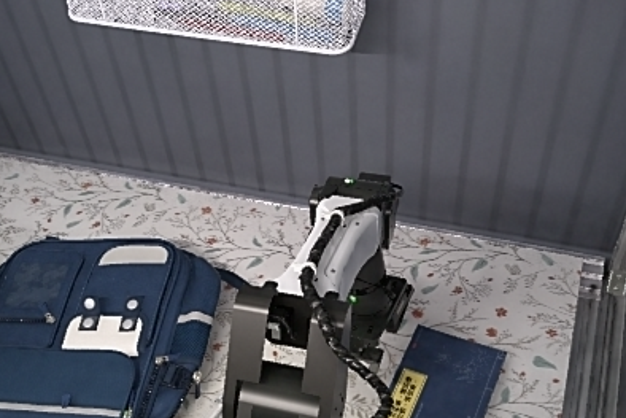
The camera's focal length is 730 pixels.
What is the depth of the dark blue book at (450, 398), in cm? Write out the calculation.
True size: about 12.5 cm
Edges: (394, 378), (486, 411)
Size in the image = sqrt((486 - 394)^2 + (411 - 378)^2) = 98 px
Distance = focal length * true size / size in the image = 730 * 12.5 / 98 = 93.1 cm
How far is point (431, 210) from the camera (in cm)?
118.0
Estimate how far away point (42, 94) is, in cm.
127.9
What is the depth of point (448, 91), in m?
1.00
